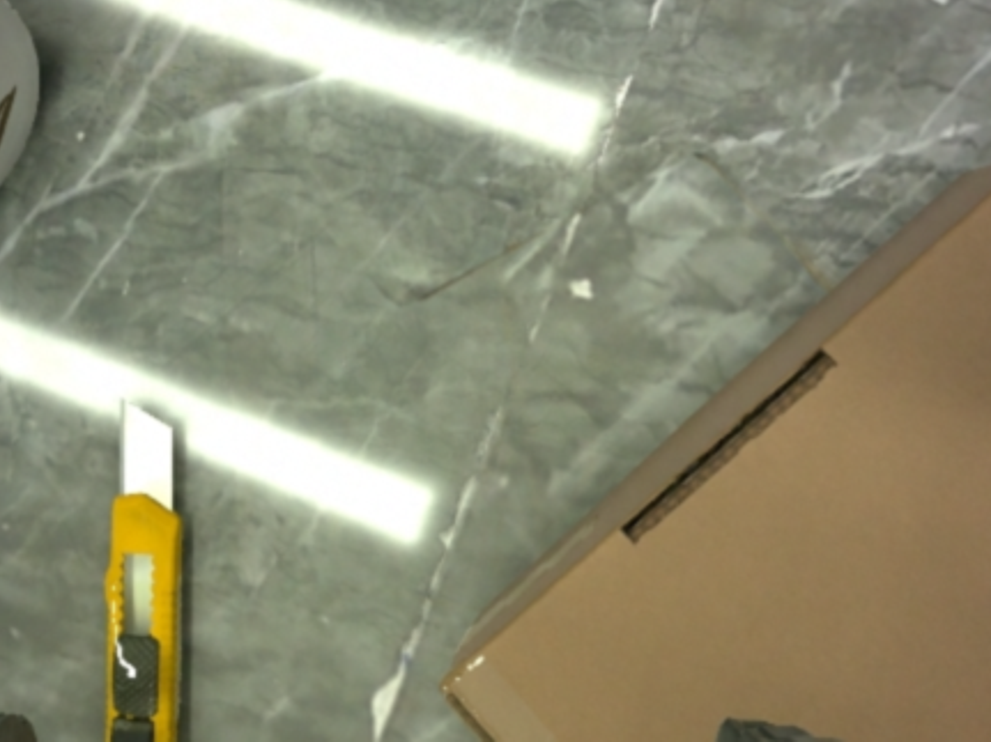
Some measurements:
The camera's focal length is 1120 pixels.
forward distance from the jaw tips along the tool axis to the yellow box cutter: 18.9 cm
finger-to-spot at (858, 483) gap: 18.2 cm
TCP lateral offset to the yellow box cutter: 7.8 cm left
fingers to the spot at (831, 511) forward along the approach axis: 12.8 cm
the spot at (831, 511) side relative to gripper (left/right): Right
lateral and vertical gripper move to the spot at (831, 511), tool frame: 9.8 cm right, 8.3 cm down
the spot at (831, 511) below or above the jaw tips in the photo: Above
